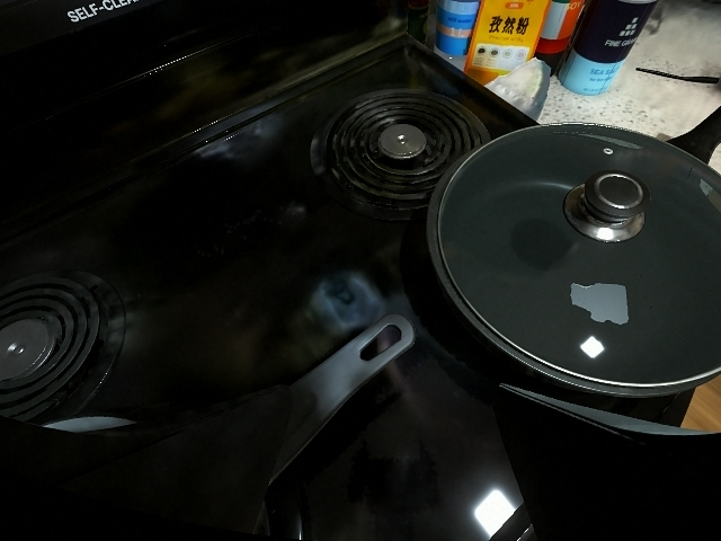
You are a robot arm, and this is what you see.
The distance from the saucepan at (x=305, y=414) to the glass lid at (x=638, y=211) is 26.6 centimeters.
The distance separating the salt canister at (x=616, y=37) and pixel (x=455, y=478) is roughly 60.9 centimeters.
Along the camera's viewing axis, the saucepan at (x=305, y=414) is 21.8 centimeters out.
Pixel (x=52, y=153) and the black frying pan at (x=448, y=292) sit about 44.3 centimeters from each other.
